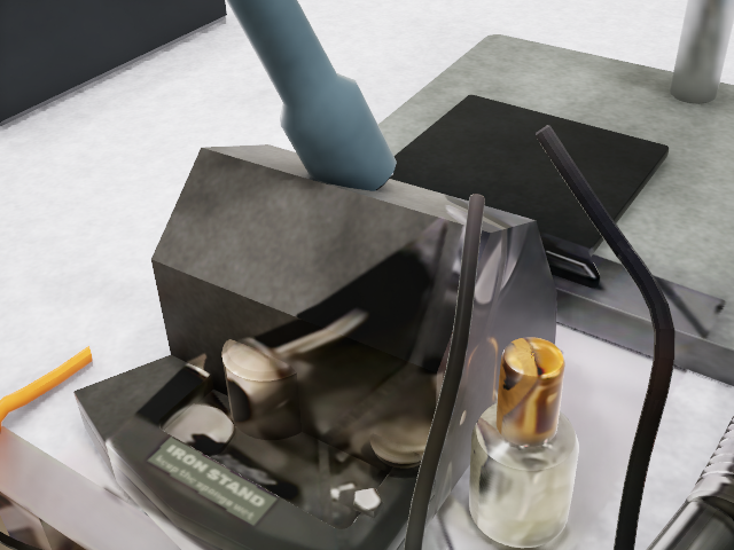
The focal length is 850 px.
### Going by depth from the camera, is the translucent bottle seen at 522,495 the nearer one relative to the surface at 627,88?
yes

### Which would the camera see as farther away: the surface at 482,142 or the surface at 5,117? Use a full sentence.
Comparing how far the surface at 482,142 and the surface at 5,117 are from the camera, the farther is the surface at 5,117.

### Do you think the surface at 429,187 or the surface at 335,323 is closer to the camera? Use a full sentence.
The surface at 429,187 and the surface at 335,323 differ in depth, and the closer of them is the surface at 335,323.

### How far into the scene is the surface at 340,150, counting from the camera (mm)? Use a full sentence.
Measured from the camera, the surface at 340,150 is 247 mm away.

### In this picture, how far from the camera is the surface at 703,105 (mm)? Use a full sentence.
Relative to the camera, the surface at 703,105 sits at a depth of 448 mm.

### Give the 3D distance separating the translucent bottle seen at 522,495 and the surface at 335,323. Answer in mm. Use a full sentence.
The distance from the translucent bottle seen at 522,495 to the surface at 335,323 is 71 mm.

